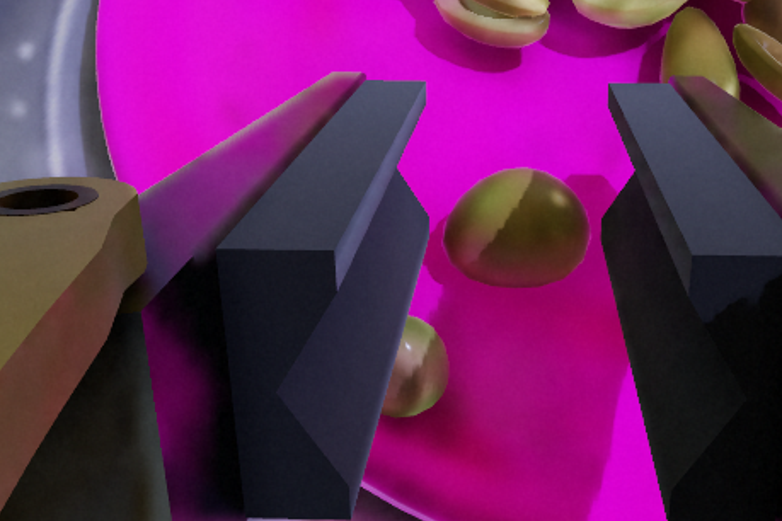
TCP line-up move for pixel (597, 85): 1.2 cm to the right / 0.6 cm up.
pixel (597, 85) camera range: 14.9 cm.
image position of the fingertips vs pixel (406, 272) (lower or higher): Higher.
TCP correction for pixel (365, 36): 2.3 cm to the left / 1.2 cm up.
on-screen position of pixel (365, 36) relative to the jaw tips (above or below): Above.
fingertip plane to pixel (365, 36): 3.3 cm.
